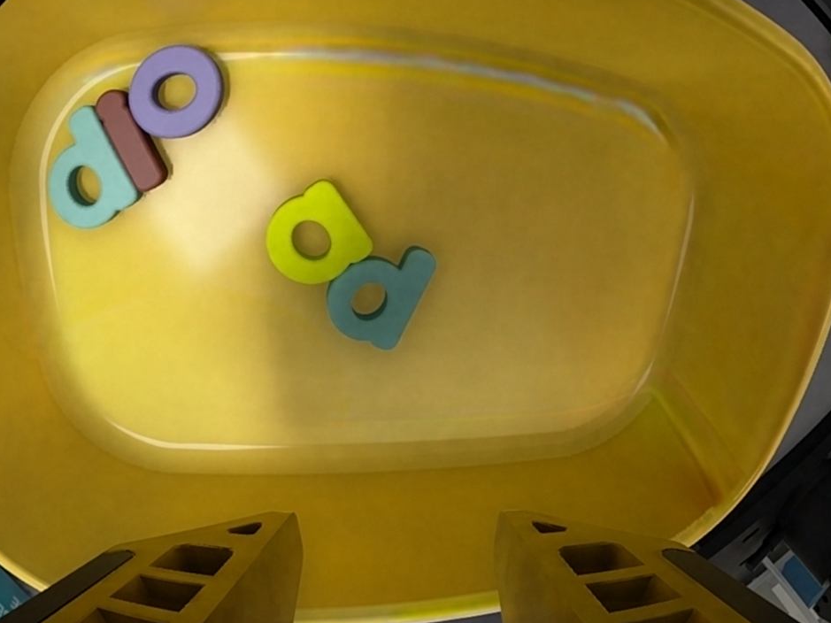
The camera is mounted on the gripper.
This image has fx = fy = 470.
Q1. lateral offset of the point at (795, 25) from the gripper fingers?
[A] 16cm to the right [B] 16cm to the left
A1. [A]

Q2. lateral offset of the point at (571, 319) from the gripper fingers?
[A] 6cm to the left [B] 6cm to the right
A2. [B]

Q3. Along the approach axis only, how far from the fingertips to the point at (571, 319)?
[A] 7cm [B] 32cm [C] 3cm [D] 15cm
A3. [A]

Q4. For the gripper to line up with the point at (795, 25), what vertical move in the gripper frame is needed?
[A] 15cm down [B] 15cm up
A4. [B]

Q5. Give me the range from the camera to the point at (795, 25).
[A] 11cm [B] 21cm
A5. [A]

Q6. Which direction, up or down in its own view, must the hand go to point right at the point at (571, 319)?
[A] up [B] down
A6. [A]

